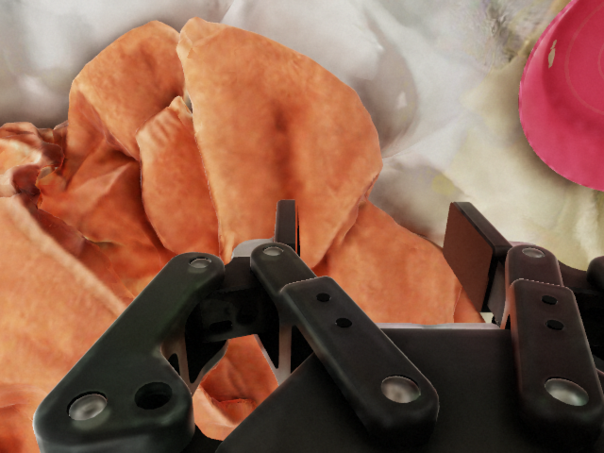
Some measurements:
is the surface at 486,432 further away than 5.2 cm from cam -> Yes.
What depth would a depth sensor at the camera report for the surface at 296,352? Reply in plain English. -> The depth is 10.1 cm.
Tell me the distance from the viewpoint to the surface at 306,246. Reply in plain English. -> Around 25.2 cm.
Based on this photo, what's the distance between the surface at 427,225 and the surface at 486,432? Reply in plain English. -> 21.9 cm
